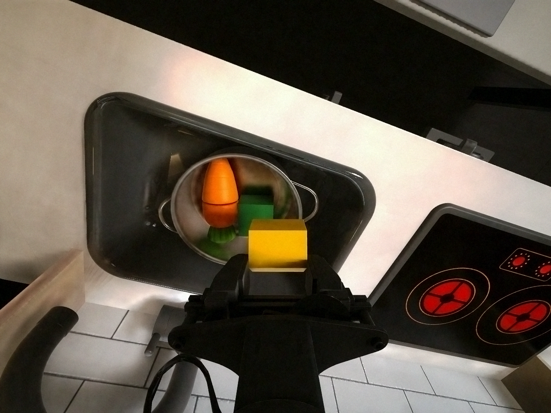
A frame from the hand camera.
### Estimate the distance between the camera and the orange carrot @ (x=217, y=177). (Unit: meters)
0.229

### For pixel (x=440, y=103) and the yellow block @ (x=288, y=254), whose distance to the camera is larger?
pixel (x=440, y=103)

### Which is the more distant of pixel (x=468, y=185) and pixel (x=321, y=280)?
pixel (x=468, y=185)

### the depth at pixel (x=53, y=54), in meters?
0.158

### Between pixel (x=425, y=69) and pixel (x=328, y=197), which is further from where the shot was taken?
pixel (x=425, y=69)

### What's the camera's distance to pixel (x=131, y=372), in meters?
0.224

